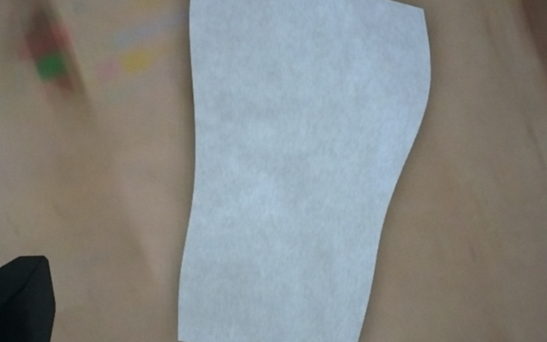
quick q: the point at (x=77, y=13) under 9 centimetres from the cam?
No.

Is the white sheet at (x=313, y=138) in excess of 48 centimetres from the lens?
No.

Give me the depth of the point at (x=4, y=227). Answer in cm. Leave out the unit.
20.0

